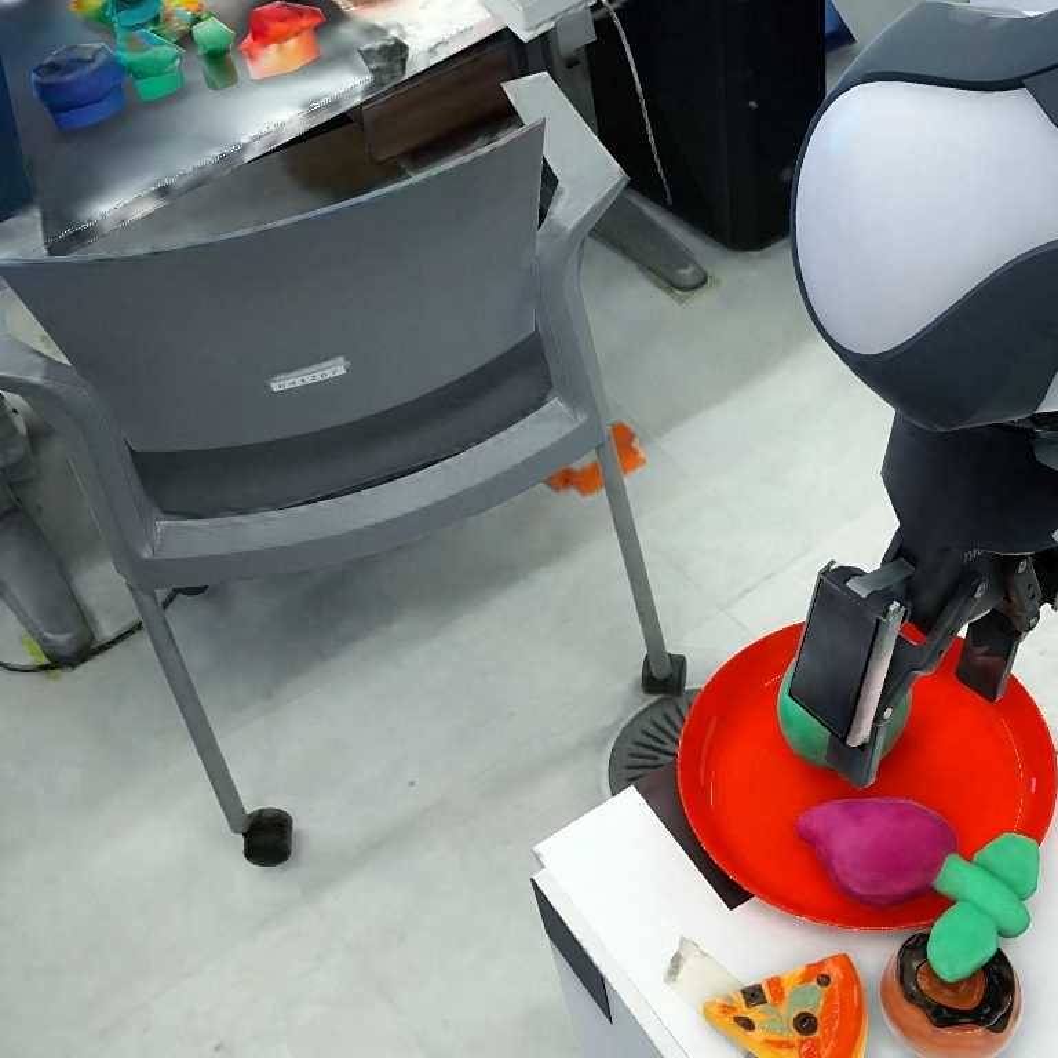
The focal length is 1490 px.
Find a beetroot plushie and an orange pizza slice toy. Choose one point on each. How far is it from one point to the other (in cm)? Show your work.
Beetroot plushie: at (861, 832), depth ≈ 66.5 cm
Orange pizza slice toy: at (802, 996), depth ≈ 64.7 cm
Gap across the image ≈ 7.3 cm
Depth gap = 66.5 - 64.7 = 1.8 cm
Straight-line distance = √(gap across the image² + depth gap²) = √(7.3² + 1.8²) = 7.5 cm
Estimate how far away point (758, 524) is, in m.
2.000
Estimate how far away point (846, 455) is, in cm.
208.0
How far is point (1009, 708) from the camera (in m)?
0.754
